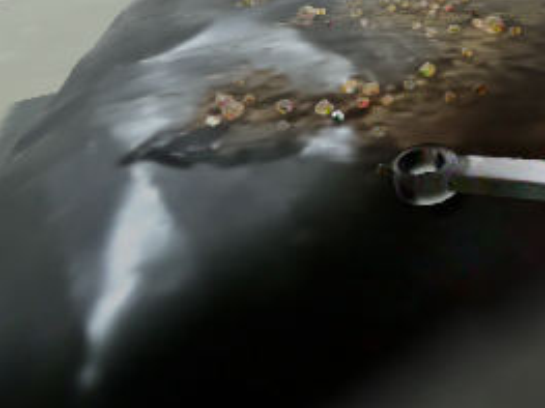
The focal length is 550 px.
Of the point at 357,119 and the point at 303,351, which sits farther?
the point at 357,119

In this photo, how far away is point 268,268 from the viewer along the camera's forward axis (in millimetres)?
144

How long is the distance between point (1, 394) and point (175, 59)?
19.0 cm

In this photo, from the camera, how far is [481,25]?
22.7 cm

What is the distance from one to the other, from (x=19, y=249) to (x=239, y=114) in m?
0.081

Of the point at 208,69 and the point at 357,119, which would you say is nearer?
the point at 357,119

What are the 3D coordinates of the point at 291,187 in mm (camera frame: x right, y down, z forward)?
(6, -5, 169)

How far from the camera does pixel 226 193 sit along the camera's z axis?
0.177 m

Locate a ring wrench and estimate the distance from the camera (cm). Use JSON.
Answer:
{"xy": [477, 179], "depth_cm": 13.4}

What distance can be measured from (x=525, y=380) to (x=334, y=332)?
0.040 m

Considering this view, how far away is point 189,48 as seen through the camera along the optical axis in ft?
0.986

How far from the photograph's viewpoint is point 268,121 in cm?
20.9

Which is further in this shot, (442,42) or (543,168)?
(442,42)

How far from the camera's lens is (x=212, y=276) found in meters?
0.148

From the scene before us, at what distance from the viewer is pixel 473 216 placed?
5.30 inches

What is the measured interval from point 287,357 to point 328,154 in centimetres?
7.7

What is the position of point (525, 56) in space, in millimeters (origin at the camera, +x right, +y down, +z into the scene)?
(97, -57, 196)

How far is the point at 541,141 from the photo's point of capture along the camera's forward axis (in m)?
0.150
